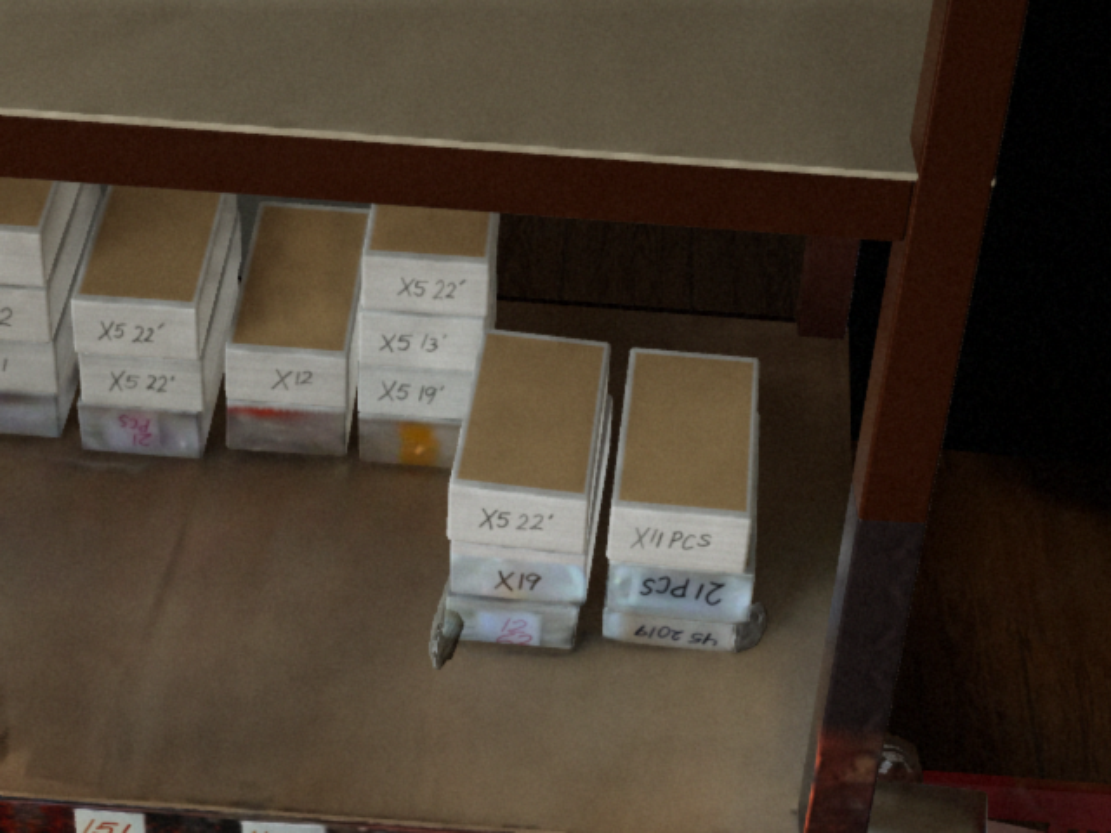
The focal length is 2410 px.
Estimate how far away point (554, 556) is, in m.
1.582
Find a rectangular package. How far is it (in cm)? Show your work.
Pixel: (561, 382)
Edge pixels: (460, 432), (598, 450)
Apparent size = √((598 - 460)² + (450 - 432)²) = 139 px
Physical size ≈ 9.3 cm
Depth = focal length · physical size / apparent size = 2410 · 9.3 / 139 = 161.2 cm
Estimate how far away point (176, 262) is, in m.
1.731
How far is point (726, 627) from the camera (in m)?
1.617
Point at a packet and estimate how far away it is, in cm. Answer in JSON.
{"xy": [441, 443], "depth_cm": 177.1}
